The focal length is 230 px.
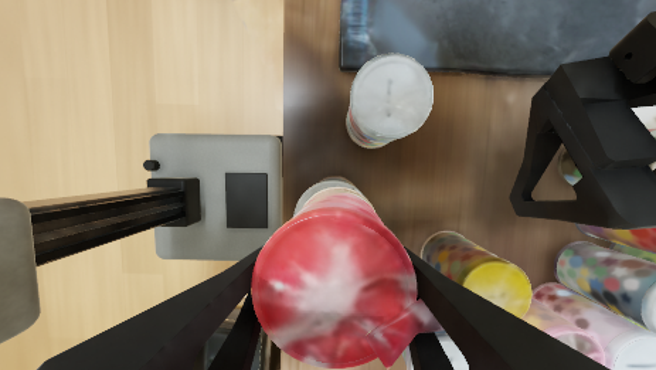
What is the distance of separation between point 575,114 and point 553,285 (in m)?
0.30

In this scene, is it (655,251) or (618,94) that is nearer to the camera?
(618,94)

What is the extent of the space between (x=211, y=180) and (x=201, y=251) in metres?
0.26

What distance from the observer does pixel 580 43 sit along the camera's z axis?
247 millimetres

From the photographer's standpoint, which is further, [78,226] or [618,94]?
[78,226]

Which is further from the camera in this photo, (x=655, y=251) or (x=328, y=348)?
(x=655, y=251)

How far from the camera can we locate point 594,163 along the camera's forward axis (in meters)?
0.08

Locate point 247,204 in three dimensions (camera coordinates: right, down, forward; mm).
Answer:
(-285, 70, 834)

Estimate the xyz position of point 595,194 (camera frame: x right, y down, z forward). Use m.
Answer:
(0.099, 0.004, 0.083)

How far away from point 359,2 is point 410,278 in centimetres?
28.7

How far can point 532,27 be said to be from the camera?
0.25 m

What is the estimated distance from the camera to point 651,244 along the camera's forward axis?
0.679ft

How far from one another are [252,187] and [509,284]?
30.10 inches

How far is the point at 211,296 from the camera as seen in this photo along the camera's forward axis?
0.06 meters

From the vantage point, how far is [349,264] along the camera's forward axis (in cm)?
8.3

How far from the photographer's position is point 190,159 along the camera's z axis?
838mm

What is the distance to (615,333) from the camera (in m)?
0.20
